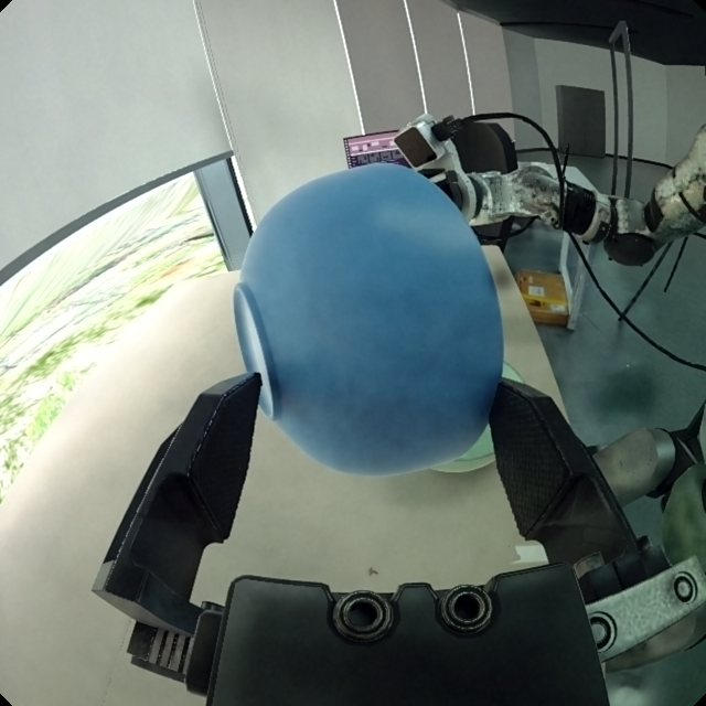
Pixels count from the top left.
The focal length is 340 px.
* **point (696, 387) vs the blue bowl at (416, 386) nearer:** blue bowl at (416, 386)
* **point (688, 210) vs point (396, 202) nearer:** point (396, 202)
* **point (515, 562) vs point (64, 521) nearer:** point (515, 562)
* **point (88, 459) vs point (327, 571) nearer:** point (327, 571)
